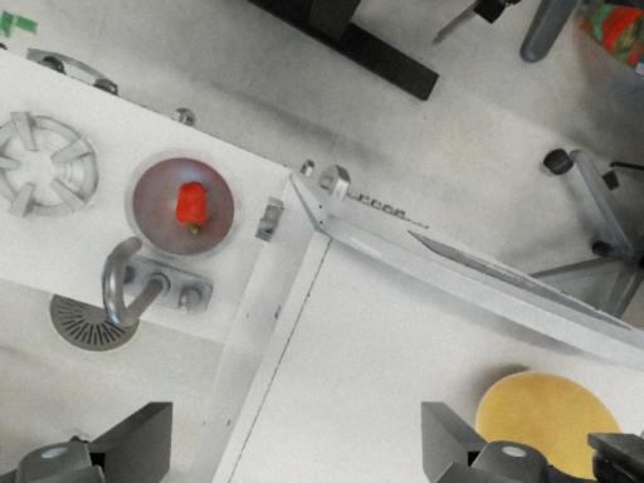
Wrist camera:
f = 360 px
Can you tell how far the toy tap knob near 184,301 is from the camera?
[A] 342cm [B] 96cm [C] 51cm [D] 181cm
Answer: [C] 51cm
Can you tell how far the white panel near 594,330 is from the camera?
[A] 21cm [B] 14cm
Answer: [B] 14cm
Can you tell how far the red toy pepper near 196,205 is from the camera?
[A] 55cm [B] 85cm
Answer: [A] 55cm
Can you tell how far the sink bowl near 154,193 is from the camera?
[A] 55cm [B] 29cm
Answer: [A] 55cm
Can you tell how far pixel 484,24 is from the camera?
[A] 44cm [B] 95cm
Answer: [B] 95cm
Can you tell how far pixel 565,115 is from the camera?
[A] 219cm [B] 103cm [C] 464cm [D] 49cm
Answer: [B] 103cm
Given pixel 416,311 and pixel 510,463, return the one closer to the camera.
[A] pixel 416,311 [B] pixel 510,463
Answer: [B] pixel 510,463
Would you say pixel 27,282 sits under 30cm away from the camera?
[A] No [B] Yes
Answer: [A] No
